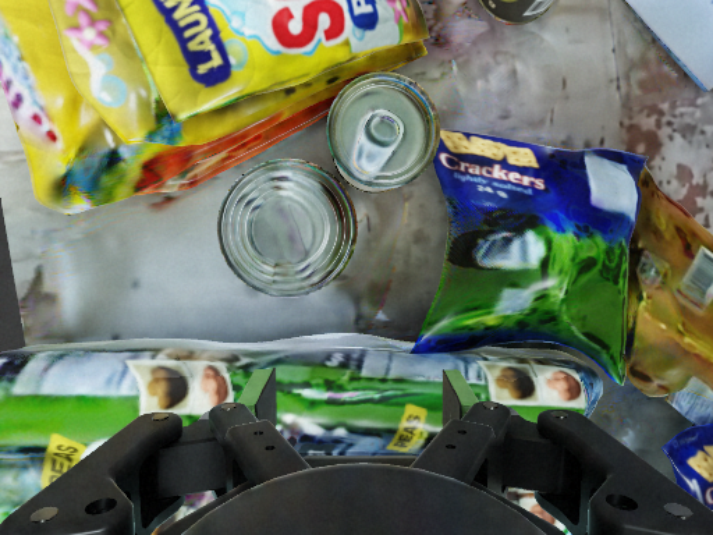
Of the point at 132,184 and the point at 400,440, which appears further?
the point at 132,184

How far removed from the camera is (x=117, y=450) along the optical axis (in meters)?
0.128

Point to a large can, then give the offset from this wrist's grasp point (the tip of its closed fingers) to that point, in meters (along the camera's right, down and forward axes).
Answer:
(293,241), offset (-0.034, -0.063, 0.061)

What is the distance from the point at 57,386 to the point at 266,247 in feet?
0.414

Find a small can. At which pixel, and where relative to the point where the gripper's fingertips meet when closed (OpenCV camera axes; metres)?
(380, 131), offset (0.011, -0.116, 0.043)

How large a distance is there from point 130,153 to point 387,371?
17.9cm

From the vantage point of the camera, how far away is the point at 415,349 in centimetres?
28.5

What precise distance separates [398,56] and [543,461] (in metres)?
0.223

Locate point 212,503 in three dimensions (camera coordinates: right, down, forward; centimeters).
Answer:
(-3.1, 5.0, 10.8)

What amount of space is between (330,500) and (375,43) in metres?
0.242

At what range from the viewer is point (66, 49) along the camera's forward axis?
0.223m

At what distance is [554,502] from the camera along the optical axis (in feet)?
0.472

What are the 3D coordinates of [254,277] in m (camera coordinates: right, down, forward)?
(-0.053, 0.005, 0.268)

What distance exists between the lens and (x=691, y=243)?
29.8 centimetres

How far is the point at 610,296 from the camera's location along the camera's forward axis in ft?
0.910

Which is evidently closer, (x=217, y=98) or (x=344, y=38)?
(x=217, y=98)

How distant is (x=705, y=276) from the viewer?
297mm

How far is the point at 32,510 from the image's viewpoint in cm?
10.2

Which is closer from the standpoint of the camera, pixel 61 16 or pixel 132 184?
pixel 61 16
